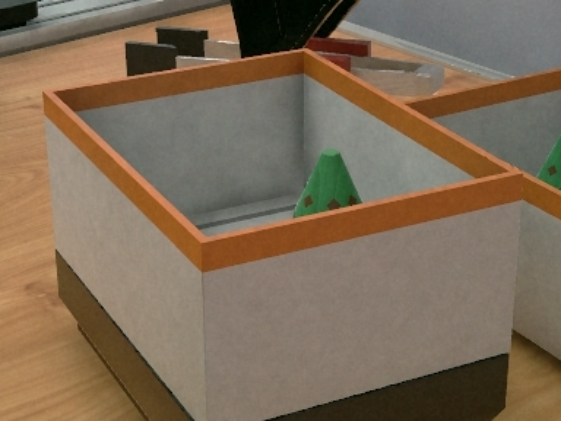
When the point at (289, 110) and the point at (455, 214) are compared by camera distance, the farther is the point at (289, 110).
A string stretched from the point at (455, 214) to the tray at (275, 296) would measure six centimetres.
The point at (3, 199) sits sixty-three centimetres from the camera.
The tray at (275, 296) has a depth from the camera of thirty-nine centimetres.
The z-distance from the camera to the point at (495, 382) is forty-four centimetres.
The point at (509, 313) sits forty-three centimetres from the camera.
